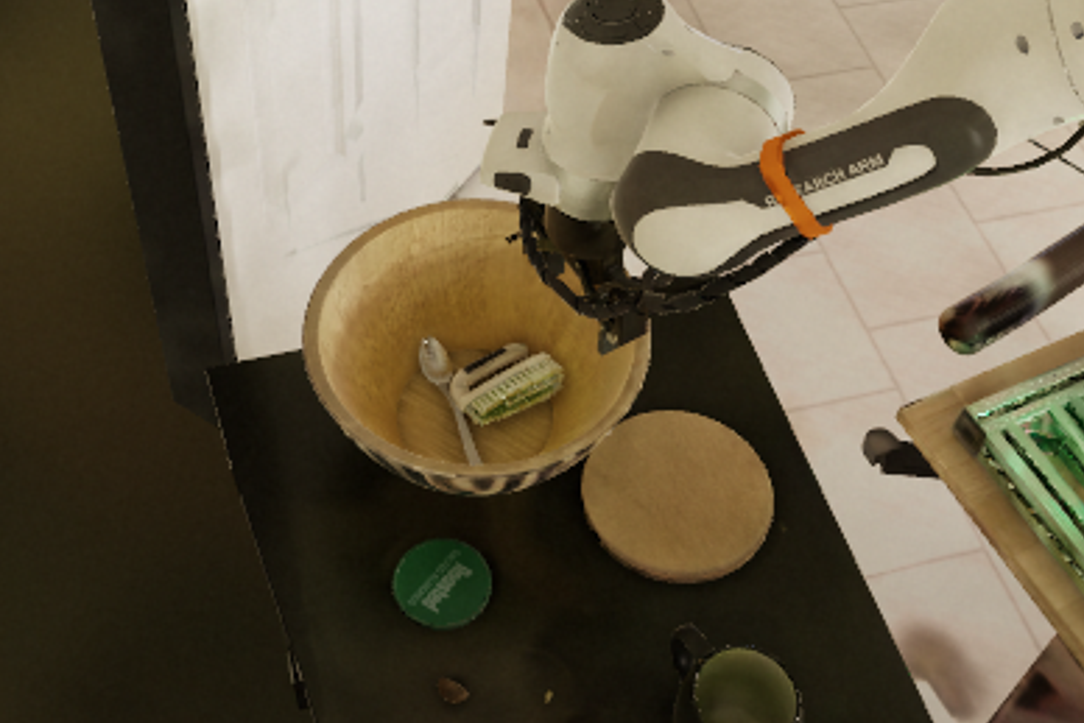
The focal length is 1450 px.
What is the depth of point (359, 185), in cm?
222.6
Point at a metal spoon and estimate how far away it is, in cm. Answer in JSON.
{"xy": [431, 350], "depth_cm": 143.5}
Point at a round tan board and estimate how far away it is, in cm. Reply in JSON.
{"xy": [663, 495], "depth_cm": 136.9}
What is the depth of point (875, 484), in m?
2.273
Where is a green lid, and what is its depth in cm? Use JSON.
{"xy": [451, 582], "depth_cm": 130.0}
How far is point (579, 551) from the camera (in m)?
1.335
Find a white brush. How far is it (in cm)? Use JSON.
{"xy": [532, 375], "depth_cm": 138.6}
